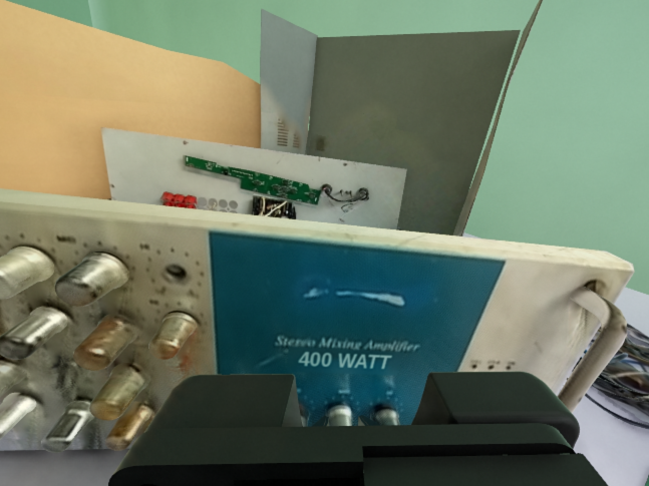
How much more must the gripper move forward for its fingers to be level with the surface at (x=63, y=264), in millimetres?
5 mm.

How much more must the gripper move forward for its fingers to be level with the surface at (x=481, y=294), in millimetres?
19 mm.

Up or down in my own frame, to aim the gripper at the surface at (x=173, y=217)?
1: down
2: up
2

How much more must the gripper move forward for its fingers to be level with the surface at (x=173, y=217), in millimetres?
9 mm.

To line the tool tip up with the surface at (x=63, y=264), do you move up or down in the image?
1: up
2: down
1

